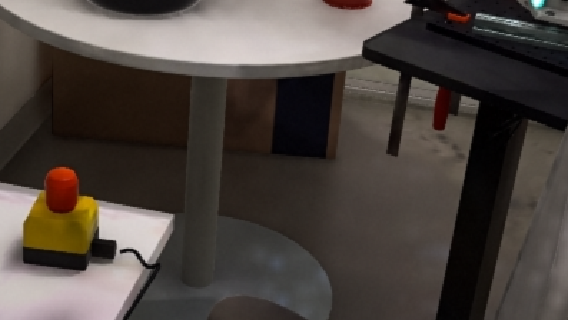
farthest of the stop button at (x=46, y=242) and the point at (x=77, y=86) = point at (x=77, y=86)
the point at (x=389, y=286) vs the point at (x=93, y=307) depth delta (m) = 1.44
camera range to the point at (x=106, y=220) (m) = 1.48
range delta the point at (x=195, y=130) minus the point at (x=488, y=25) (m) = 0.61
